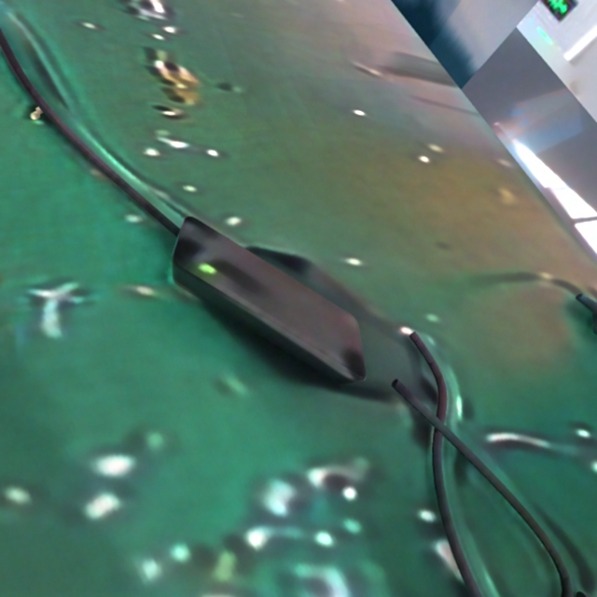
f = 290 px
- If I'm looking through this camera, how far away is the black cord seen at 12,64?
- 206 mm
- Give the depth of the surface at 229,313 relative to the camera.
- 202 mm
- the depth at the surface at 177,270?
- 180 mm
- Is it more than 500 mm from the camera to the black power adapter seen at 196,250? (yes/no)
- no
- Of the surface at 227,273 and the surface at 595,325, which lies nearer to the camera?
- the surface at 227,273
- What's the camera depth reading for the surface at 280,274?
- 198 mm
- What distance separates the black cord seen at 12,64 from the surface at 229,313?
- 233 mm
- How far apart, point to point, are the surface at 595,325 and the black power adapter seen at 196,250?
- 485 mm
